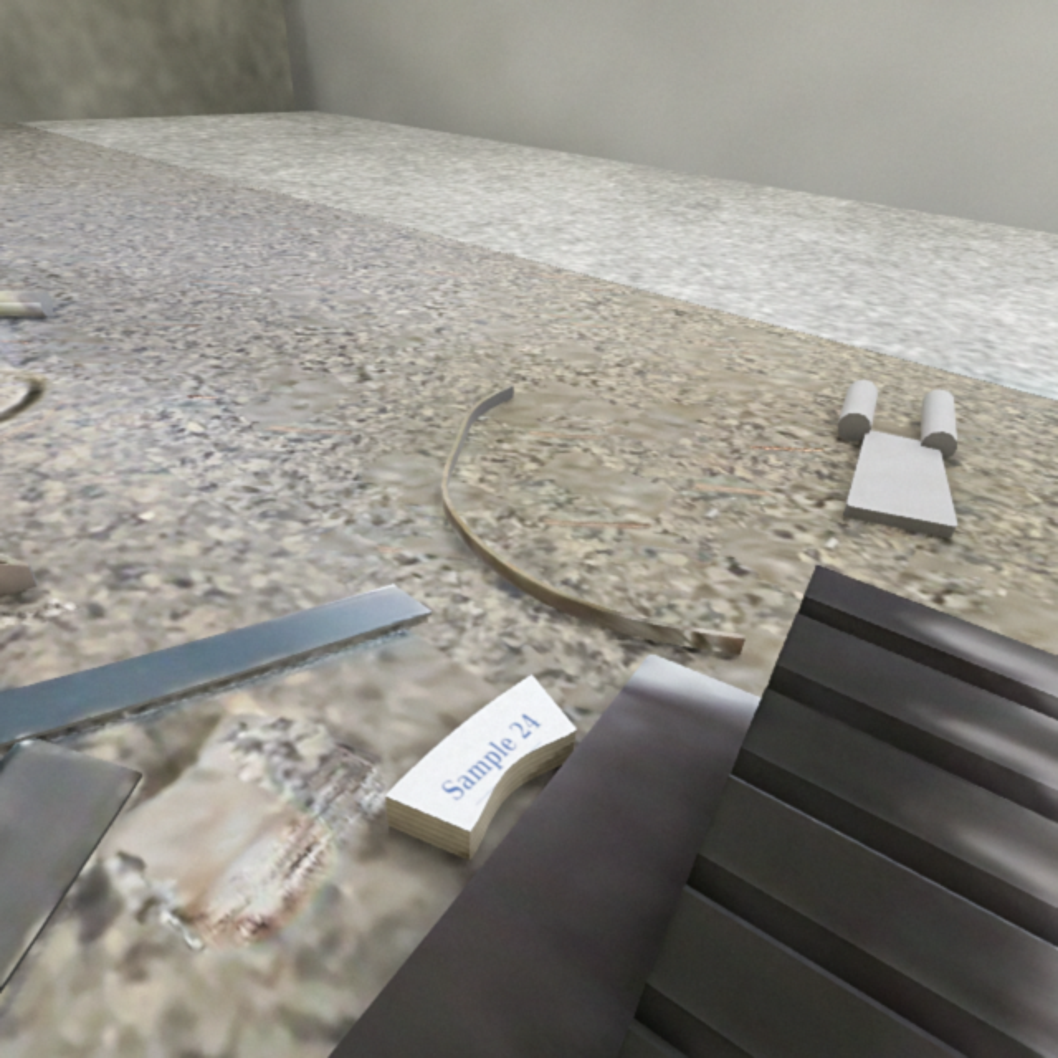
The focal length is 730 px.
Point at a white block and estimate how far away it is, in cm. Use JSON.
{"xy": [513, 741], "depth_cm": 19.0}
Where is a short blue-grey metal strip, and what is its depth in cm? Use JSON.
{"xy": [100, 686], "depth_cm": 21.0}
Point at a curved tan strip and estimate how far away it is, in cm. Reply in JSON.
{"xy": [635, 624], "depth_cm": 24.1}
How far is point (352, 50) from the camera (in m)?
1.44
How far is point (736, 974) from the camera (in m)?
0.11
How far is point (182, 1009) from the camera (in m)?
0.15
